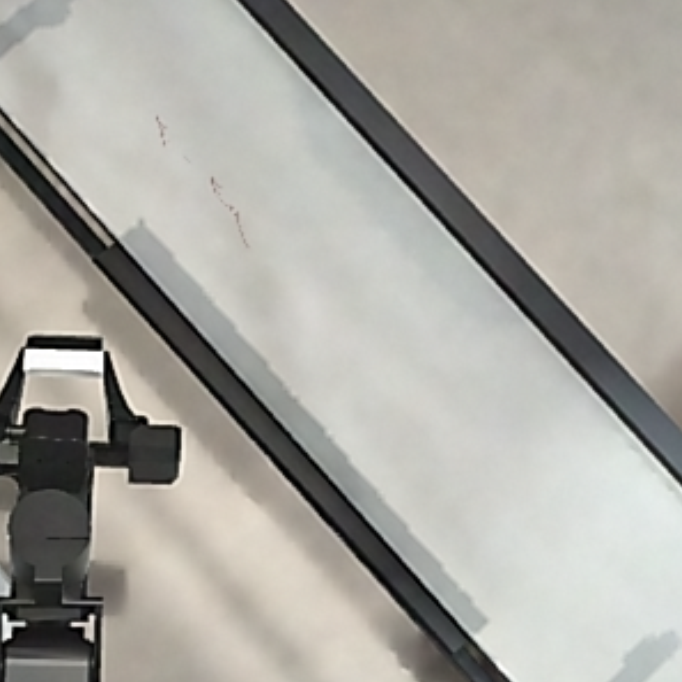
pixel (x=189, y=313) vs the whiteboard eraser near (x=74, y=350) nearer: The whiteboard eraser near (x=74, y=350).
pixel (x=164, y=132) distance to camera: 145cm.
distance from camera to pixel (x=660, y=233): 254cm.
pixel (x=386, y=161) / the whiteboard eraser near (x=74, y=350) distance: 34cm.
depth offset pixel (x=115, y=651) relative to pixel (x=386, y=161): 121cm.
closer: pixel (x=389, y=575) or pixel (x=262, y=58): Pixel (x=262, y=58).
estimated 3D distance, pixel (x=389, y=575) to pixel (x=115, y=651): 53cm.
